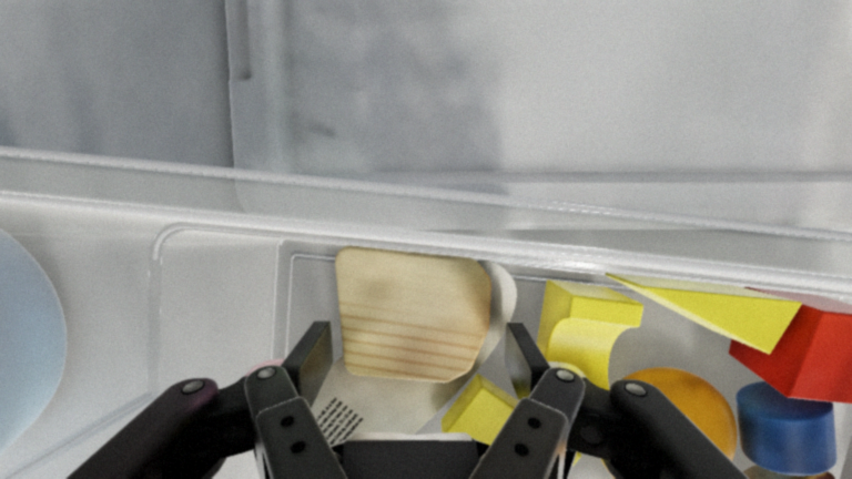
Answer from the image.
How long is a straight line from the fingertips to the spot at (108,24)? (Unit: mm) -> 201 millimetres
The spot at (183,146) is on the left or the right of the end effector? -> left
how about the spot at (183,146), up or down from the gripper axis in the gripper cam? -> up
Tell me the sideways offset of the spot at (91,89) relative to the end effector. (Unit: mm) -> left 152 millimetres
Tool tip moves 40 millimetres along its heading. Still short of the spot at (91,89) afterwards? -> no
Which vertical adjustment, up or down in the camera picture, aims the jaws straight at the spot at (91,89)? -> up
